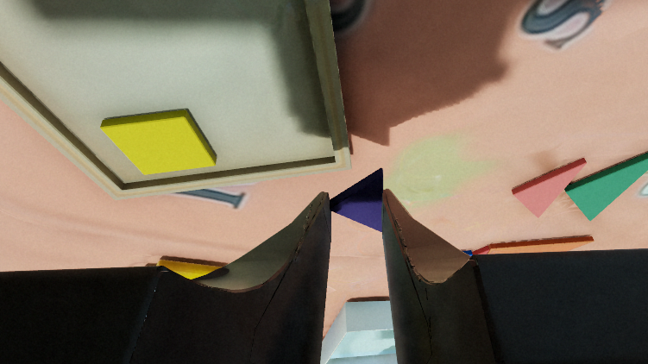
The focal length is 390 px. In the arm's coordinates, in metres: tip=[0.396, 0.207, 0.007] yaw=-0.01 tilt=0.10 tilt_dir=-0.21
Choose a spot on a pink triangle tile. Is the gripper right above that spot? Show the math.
Pink triangle tile: pixel (542, 187)
Going straight down, the gripper lands at: (346, 132)
Error right in the picture ≈ 0.114 m
Error up in the picture ≈ -0.079 m
Picture right, in the arm's axes = (cos(yaw), sin(yaw)) = (cos(-0.01), sin(-0.01)) = (1.000, -0.010)
Picture up, in the arm's axes = (-sin(yaw), cos(yaw)) = (0.010, 1.000)
Move = error right × picture right + error up × picture up = 0.114 × (1.000, -0.010) + (-0.079) × (0.010, 1.000) = (0.113, -0.080) m
New position = tip + move = (0.396, 0.207) + (0.113, -0.080) = (0.509, 0.127) m
Distance to move = √(0.113² + (-0.080)²) = 0.138 m
Lined up (within 0.02 m)? 0.138 ≥ 0.02, so no
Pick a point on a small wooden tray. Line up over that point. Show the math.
Small wooden tray: pixel (152, 12)
Going straight down, the gripper lands at: (346, 132)
Error right in the picture ≈ -0.052 m
Error up in the picture ≈ 0.055 m
Picture right, in the arm's axes = (cos(yaw), sin(yaw)) = (cos(-0.01), sin(-0.01)) = (1.000, -0.010)
Picture up, in the arm's axes = (-sin(yaw), cos(yaw)) = (0.010, 1.000)
Move = error right × picture right + error up × picture up = -0.052 × (1.000, -0.010) + 0.055 × (0.010, 1.000) = (-0.051, 0.056) m
New position = tip + move = (0.396, 0.207) + (-0.051, 0.056) = (0.345, 0.263) m
Distance to move = √((-0.051)² + 0.056²) = 0.076 m
Lined up before moving (within 0.02 m)? 0.076 ≥ 0.02, so no
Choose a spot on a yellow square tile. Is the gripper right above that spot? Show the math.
Yellow square tile: pixel (141, 134)
Going straight down, the gripper lands at: (346, 132)
Error right in the picture ≈ -0.075 m
Error up in the picture ≈ 0.011 m
Picture right, in the arm's axes = (cos(yaw), sin(yaw)) = (cos(-0.01), sin(-0.01)) = (1.000, -0.010)
Picture up, in the arm's axes = (-sin(yaw), cos(yaw)) = (0.010, 1.000)
Move = error right × picture right + error up × picture up = -0.075 × (1.000, -0.010) + 0.011 × (0.010, 1.000) = (-0.075, 0.012) m
New position = tip + move = (0.396, 0.207) + (-0.075, 0.012) = (0.321, 0.219) m
Distance to move = √((-0.075)² + 0.012²) = 0.076 m
Lined up (within 0.02 m)? 0.076 ≥ 0.02, so no
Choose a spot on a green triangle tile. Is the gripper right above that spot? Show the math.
Green triangle tile: pixel (589, 193)
Going straight down, the gripper lands at: (346, 132)
Error right in the picture ≈ 0.150 m
Error up in the picture ≈ -0.092 m
Picture right, in the arm's axes = (cos(yaw), sin(yaw)) = (cos(-0.01), sin(-0.01)) = (1.000, -0.010)
Picture up, in the arm's axes = (-sin(yaw), cos(yaw)) = (0.010, 1.000)
Move = error right × picture right + error up × picture up = 0.150 × (1.000, -0.010) + (-0.092) × (0.010, 1.000) = (0.149, -0.093) m
New position = tip + move = (0.396, 0.207) + (0.149, -0.093) = (0.545, 0.114) m
Distance to move = √(0.149² + (-0.093)²) = 0.176 m
Lined up (within 0.02 m)? 0.176 ≥ 0.02, so no
